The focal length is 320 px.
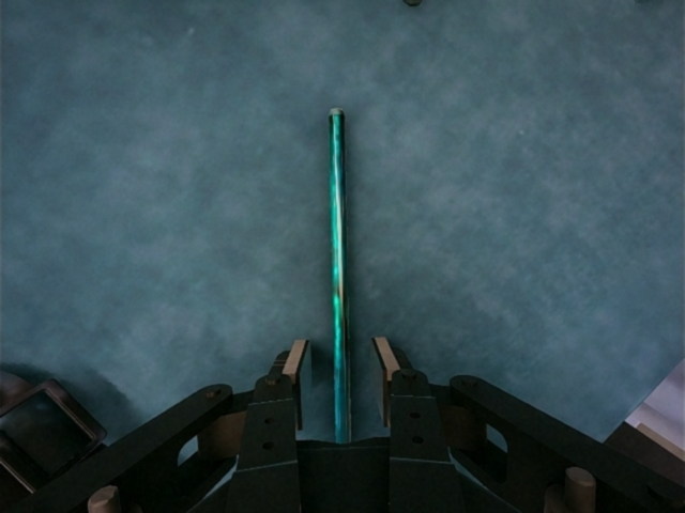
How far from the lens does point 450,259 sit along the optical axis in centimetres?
15.5

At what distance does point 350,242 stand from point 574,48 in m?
0.135

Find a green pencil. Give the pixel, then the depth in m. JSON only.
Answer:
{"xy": [340, 187], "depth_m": 0.141}

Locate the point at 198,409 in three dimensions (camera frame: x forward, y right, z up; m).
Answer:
(0.093, -0.042, -0.045)

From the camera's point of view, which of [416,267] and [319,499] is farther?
[416,267]

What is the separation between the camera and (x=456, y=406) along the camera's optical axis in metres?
0.099

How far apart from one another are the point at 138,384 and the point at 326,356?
0.092 m

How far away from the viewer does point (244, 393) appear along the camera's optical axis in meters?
0.110

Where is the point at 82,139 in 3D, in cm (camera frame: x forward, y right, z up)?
(13.9, -11.3, 5.1)

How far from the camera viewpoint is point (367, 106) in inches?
5.67

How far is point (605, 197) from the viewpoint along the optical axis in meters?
0.155

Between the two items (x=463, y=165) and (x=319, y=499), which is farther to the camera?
(x=463, y=165)

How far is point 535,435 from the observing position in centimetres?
7.7

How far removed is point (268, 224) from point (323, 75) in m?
0.071

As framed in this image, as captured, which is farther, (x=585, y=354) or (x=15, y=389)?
(x=585, y=354)

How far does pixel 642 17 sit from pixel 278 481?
22.8cm

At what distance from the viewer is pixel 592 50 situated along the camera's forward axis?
5.75 inches

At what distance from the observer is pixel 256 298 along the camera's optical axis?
152 mm
